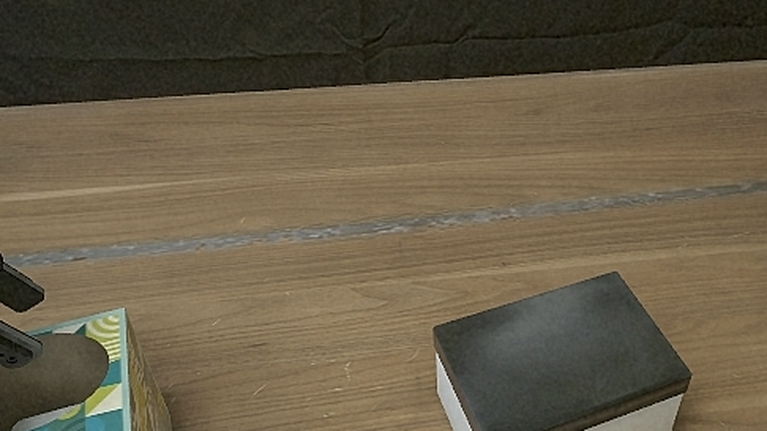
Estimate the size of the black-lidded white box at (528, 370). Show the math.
Actual span: about 16.5 cm
Opposite edges: (457, 397), (656, 323)
Span in pixels = sqrt((656 - 457)^2 + (397 - 323)^2) = 212 px
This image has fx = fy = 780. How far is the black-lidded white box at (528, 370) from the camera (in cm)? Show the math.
Distance = focal length * actual span / span in pixels = 780 * 16.5 / 212 = 60.7 cm
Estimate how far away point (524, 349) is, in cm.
58.5
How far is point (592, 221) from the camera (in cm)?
81.4
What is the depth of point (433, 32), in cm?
97.1
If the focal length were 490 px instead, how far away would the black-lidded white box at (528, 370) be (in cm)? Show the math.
Distance = focal length * actual span / span in pixels = 490 * 16.5 / 212 = 38.1 cm
